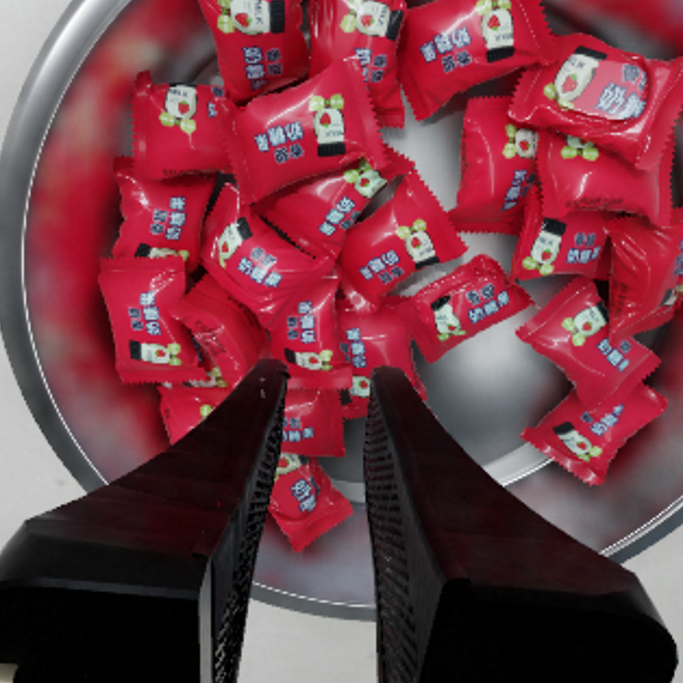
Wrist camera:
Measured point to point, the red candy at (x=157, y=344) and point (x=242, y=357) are 2.7 centimetres apart.
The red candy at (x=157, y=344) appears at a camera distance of 16.7 centimetres.
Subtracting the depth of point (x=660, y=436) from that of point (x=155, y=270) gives -3.1 centimetres.
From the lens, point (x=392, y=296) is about 18.0 centimetres away.
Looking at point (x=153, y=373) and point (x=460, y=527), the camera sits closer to point (x=460, y=527).
